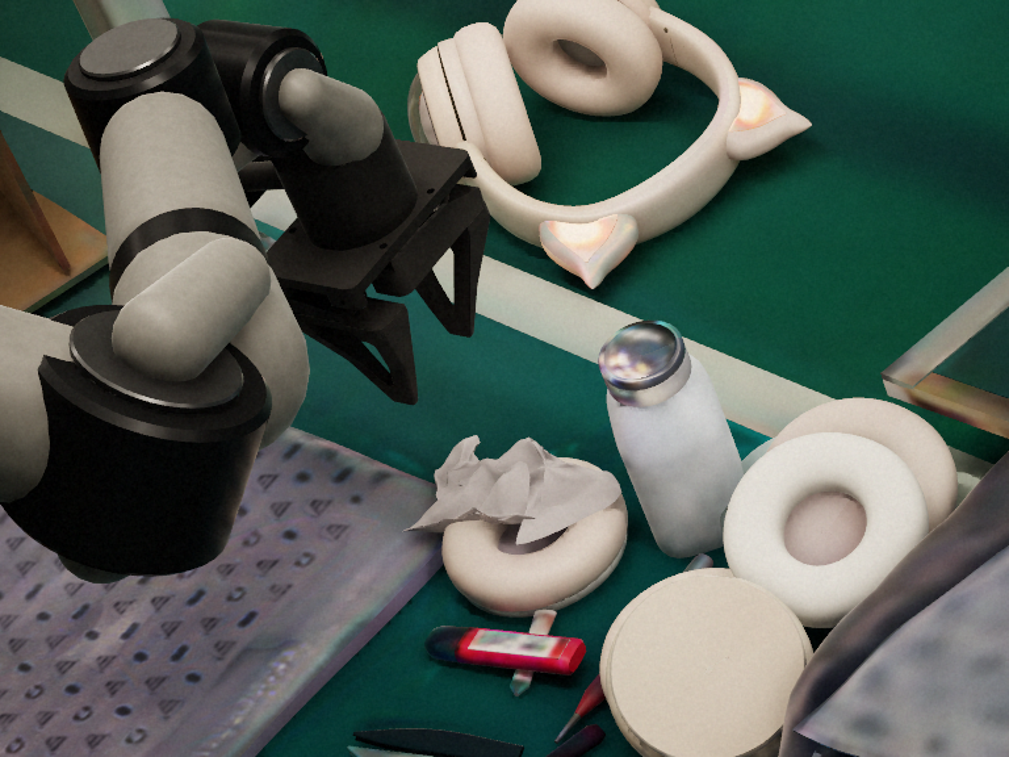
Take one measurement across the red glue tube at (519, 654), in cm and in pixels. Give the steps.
Physical size ≈ 1.9 cm
Endpoints: (518, 670), (522, 632)
Apparent size = √((522 − 518)² + (670 − 632)²) = 38 px
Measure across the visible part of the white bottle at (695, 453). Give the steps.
Physical size ≈ 5.3 cm
Endpoints: (630, 480), (732, 439)
Apparent size = √((732 − 630)² + (480 − 439)²) = 110 px
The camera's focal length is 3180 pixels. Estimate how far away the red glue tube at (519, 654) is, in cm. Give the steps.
Distance from the camera = focal length × physical size / apparent size = 3180 × 1.9 / 38 = 159.0 cm
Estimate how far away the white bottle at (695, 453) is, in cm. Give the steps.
Distance from the camera = focal length × physical size / apparent size = 3180 × 5.3 / 110 = 153.2 cm
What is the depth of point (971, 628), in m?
1.316
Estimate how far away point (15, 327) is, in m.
1.109
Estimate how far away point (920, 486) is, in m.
1.453
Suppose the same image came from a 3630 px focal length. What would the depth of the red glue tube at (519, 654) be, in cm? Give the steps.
Distance from the camera = focal length × physical size / apparent size = 3630 × 1.9 / 38 = 181.5 cm
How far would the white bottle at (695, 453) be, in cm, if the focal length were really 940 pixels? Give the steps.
Distance from the camera = focal length × physical size / apparent size = 940 × 5.3 / 110 = 45.3 cm
